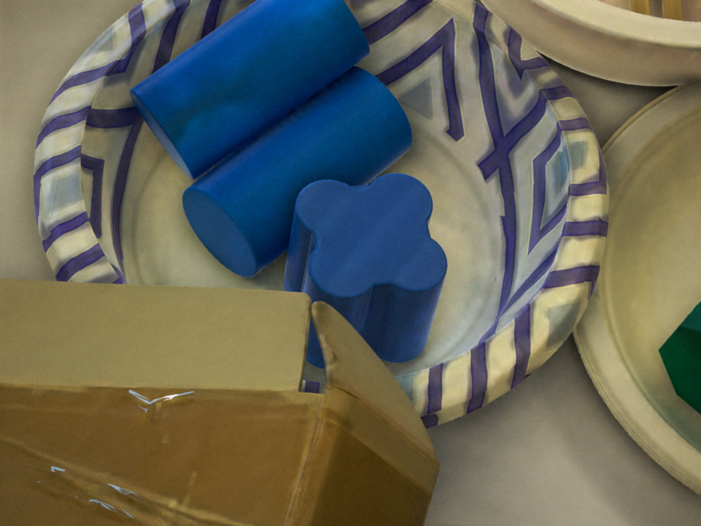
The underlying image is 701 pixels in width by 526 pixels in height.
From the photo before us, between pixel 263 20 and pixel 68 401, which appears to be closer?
pixel 68 401

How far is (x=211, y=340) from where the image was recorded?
0.612 m

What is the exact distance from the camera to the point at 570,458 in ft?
2.263

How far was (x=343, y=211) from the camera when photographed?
0.671m

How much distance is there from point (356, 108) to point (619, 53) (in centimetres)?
7.7

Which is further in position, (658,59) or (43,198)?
(658,59)

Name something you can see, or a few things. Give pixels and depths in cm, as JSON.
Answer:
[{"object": "blue cylinder", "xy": [211, 74], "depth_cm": 68.5}]

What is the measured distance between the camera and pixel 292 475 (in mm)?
576

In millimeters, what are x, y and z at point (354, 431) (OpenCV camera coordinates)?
(1, 38, 588)

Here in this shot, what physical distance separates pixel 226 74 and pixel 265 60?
11 millimetres

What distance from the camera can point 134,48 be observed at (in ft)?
2.289

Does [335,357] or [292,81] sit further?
[292,81]

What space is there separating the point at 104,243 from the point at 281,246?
1.88 inches

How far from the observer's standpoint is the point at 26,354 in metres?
0.619

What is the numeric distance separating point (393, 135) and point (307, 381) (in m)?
0.089

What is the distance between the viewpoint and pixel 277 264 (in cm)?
70.9

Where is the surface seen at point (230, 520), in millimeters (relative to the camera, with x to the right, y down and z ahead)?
(-26, 57, 573)

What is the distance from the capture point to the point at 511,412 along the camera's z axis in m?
0.695
